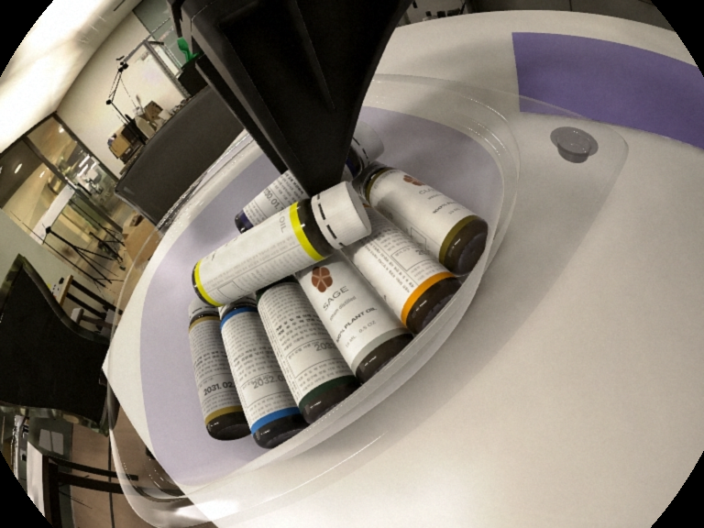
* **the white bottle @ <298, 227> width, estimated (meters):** 0.02
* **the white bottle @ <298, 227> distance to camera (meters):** 0.09
